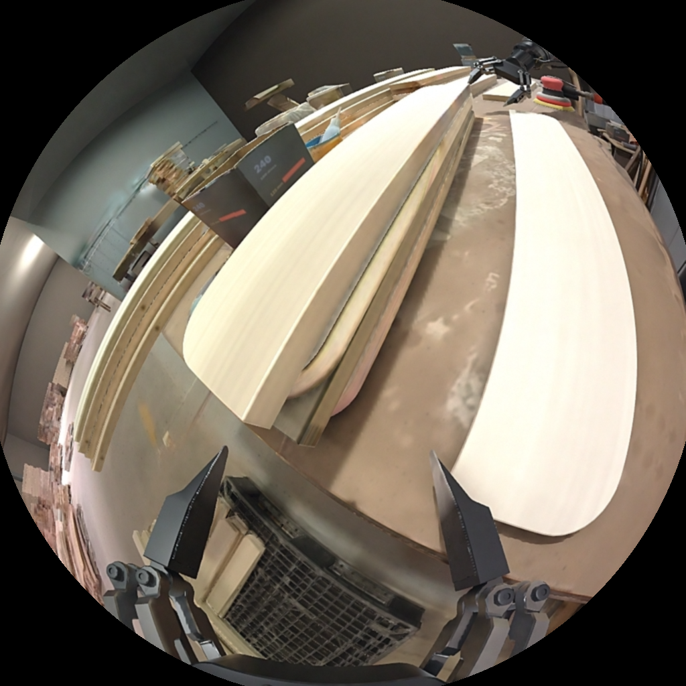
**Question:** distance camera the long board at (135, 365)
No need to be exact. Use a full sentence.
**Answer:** In camera coordinates, the long board at (135, 365) has a depth of 32 cm.

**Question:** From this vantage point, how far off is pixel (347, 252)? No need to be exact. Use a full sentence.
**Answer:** The distance between the lens and pixel (347, 252) is 11 cm.

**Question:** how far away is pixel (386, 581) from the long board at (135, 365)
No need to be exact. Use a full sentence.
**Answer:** The segment joining the long board at (135, 365) and pixel (386, 581) has a length of 101 cm.

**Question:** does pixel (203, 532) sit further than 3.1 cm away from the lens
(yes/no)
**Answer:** Yes

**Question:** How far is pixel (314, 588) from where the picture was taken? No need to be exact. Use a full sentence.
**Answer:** Measured from the camera, pixel (314, 588) is 55 cm away.

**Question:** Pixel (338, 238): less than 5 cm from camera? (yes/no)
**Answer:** No

